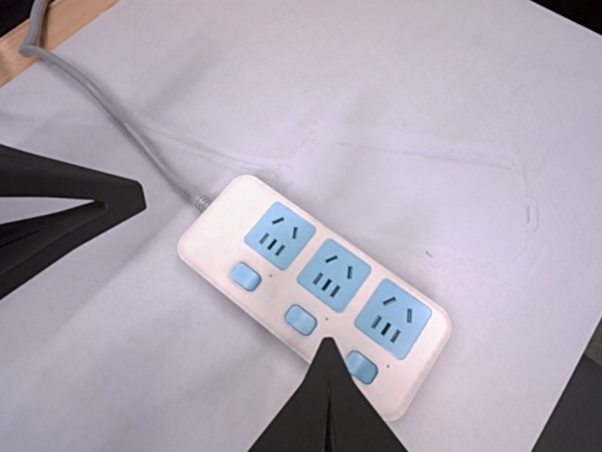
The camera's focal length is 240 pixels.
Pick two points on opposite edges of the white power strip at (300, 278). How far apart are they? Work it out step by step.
Actual size ≈ 18.2 cm
Edges: (196, 199), (427, 374)
Apparent size = √((427 - 196)² + (374 - 199)²) = 290 px
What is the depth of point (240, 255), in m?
0.14
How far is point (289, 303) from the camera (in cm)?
13.7
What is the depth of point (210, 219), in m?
0.15
